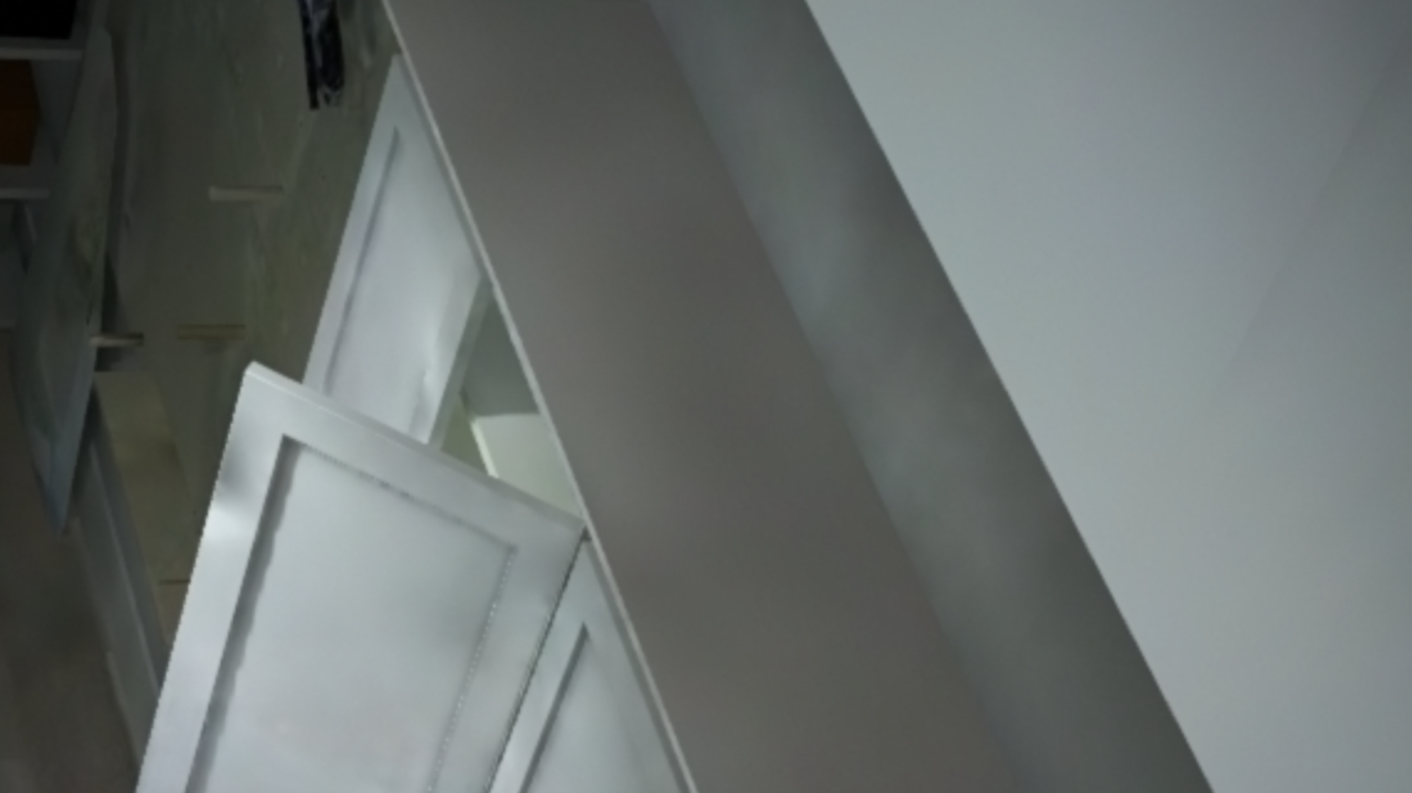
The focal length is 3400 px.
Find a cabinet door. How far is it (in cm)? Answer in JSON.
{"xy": [343, 784], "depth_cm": 379.7}
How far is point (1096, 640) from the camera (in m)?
3.131
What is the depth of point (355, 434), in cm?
346.4
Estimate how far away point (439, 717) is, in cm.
367.8
